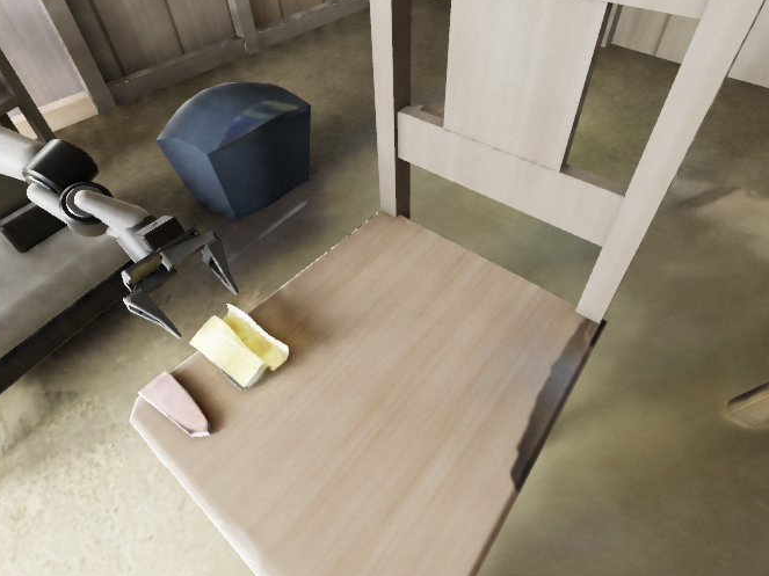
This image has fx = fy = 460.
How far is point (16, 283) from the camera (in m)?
1.02
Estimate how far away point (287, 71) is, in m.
2.16
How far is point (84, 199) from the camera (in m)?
0.55
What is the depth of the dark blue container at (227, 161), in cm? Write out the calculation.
True span ≈ 43.8 cm
Opposite edges: (183, 182), (305, 102)
Span in the image = √((305 - 183)² + (182 - 102)²) = 146 px
Distance from the camera = focal length · true span / span in the image = 460 · 43.8 / 146 = 138.0 cm
